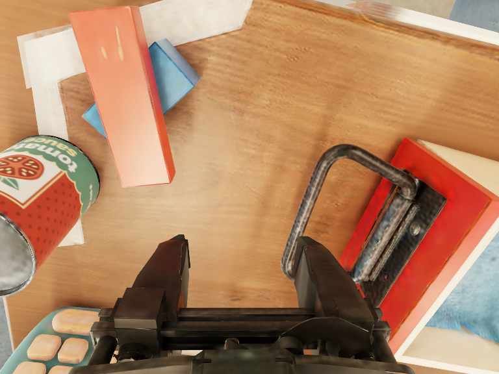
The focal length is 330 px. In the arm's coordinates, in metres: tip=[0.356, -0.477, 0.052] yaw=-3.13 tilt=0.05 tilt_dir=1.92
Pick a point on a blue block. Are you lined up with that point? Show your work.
Blue block: pixel (180, 76)
Spot straight below the gripper: (242, 171)
Error right in the image ≈ -0.031 m
Error up in the image ≈ 0.067 m
Image right, in the arm's axes = (cos(yaw), sin(yaw)) = (cos(-3.13), sin(-3.13)) = (-1.000, -0.012)
Image up, in the arm's axes = (-sin(yaw), cos(yaw)) = (0.012, -1.000)
Move = error right × image right + error up × image up = -0.031 × (-1.000, -0.012) + 0.067 × (0.012, -1.000) = (0.032, -0.067) m
Goal = tip + move = (0.356, -0.477) + (0.032, -0.067) = (0.388, -0.544) m
Distance to move = √(0.032² + (-0.067)²) = 0.074 m
Lined up (within 0.02 m)? 0.074 ≥ 0.02, so no
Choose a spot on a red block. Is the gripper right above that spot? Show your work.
Red block: pixel (134, 128)
Spot straight below the gripper: (242, 171)
Error right in the image ≈ -0.055 m
Error up in the image ≈ 0.045 m
Image right, in the arm's axes = (cos(yaw), sin(yaw)) = (cos(-3.13), sin(-3.13)) = (-1.000, -0.012)
Image up, in the arm's axes = (-sin(yaw), cos(yaw)) = (0.012, -1.000)
Move = error right × image right + error up × image up = -0.055 × (-1.000, -0.012) + 0.045 × (0.012, -1.000) = (0.056, -0.044) m
Goal = tip + move = (0.356, -0.477) + (0.056, -0.044) = (0.412, -0.521) m
Distance to move = √(0.056² + (-0.044)²) = 0.071 m
Lined up (within 0.02 m)? 0.071 ≥ 0.02, so no
